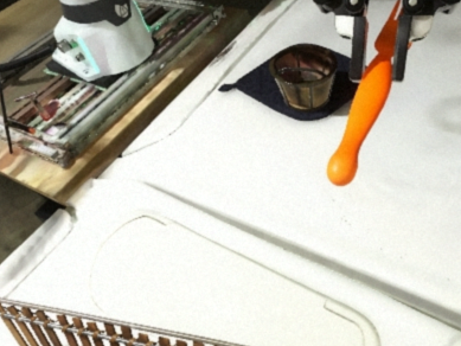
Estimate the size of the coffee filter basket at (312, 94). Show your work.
Actual size ≈ 9.9 cm
Opposite edges: (303, 45), (303, 112)
Size in pixels = 112 − 45 = 67 px
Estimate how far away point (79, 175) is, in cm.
71.1
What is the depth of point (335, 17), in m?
0.254
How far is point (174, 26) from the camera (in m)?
0.983
